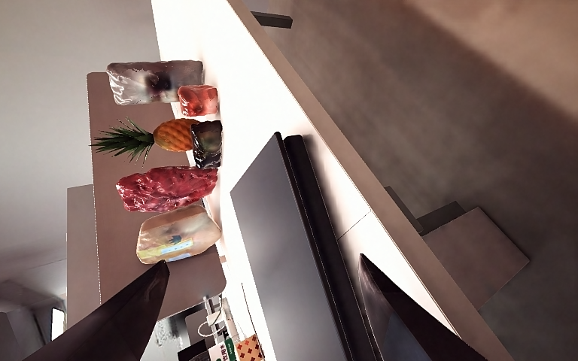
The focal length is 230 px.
Side to side, the width of the dark snack bag @ [206, 147] is about 5.6 cm.
The range from the camera to the grey packet @ [142, 86] is 44.6 cm.
